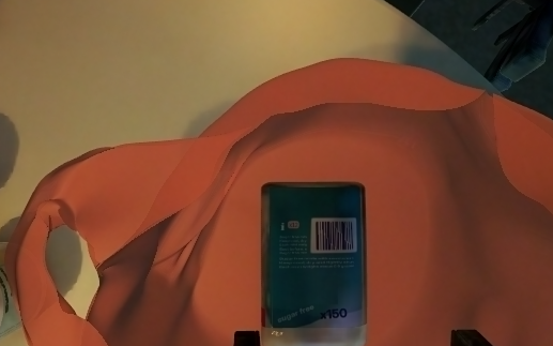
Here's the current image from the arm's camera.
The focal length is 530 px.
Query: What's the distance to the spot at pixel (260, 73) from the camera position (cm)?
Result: 33.4 centimeters
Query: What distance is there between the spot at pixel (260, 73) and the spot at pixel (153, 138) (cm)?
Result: 7.8 centimeters
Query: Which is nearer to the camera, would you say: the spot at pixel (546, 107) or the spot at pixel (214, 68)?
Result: The spot at pixel (214, 68)
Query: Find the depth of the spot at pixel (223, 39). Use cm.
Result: 33.4 centimeters
